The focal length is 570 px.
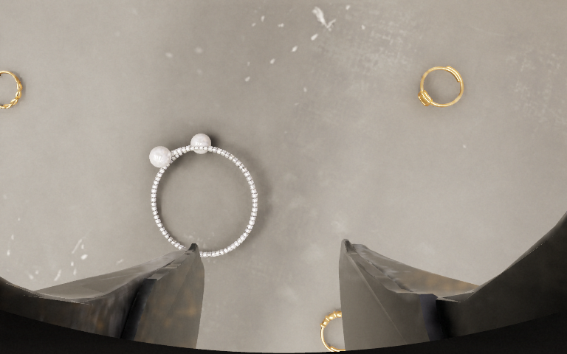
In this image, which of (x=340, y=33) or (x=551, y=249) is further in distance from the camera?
(x=340, y=33)

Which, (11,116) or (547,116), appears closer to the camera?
(547,116)

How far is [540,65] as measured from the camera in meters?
0.284

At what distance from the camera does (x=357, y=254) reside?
0.372 feet

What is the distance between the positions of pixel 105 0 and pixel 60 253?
13.7 centimetres

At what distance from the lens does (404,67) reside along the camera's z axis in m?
0.290

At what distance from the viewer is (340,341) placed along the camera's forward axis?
288 millimetres

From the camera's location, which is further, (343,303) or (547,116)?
(547,116)

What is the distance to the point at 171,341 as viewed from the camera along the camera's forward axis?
10.3 cm

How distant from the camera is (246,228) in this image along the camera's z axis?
0.287 m

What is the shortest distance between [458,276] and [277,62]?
14.2 cm

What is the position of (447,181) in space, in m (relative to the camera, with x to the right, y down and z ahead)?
(0.082, 0.002, 0.286)

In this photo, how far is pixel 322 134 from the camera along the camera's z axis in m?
0.293

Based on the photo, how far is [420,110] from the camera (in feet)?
0.948

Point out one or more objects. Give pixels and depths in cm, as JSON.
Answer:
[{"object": "silver bracelet", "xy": [166, 158], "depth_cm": 28.3}, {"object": "gold ring", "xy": [6, 106], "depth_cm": 30.6}]

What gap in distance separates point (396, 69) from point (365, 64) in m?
0.016

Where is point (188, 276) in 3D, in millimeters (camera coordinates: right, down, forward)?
(-20, 21, 119)

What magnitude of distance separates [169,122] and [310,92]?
0.075m
